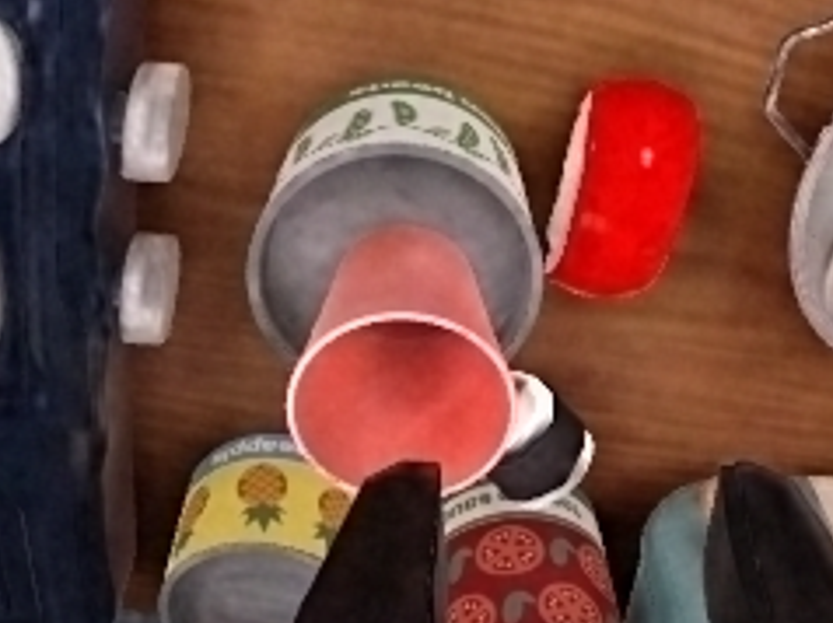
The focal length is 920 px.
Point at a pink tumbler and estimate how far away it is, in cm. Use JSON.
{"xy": [393, 334], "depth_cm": 21.6}
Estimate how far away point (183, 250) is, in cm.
24.8
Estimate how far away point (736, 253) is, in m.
0.266
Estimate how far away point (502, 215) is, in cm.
20.4
